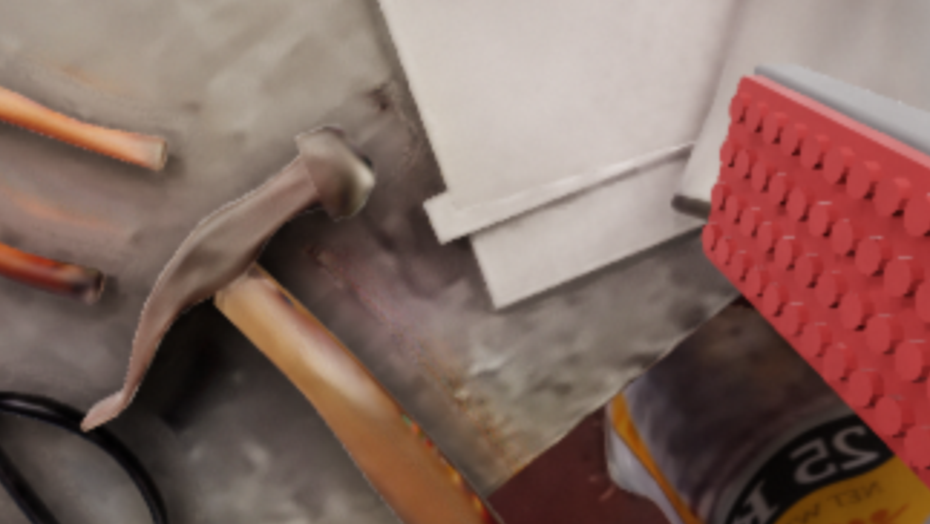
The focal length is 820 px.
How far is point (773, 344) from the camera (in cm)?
97.5
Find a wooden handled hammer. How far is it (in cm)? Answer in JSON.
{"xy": [226, 234], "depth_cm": 26.6}
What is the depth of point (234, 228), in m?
0.27
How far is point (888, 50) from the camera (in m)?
0.21
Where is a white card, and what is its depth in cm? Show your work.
Pixel: (562, 249)
Opposite edges: (579, 190), (609, 264)
Apparent span = sqrt((609 - 579)**2 + (264 - 190)**2) = 80 px
Real span ~ 3.0 cm
Depth = focal length * real span / apparent span = 820 * 3.0 / 80 = 30.8 cm
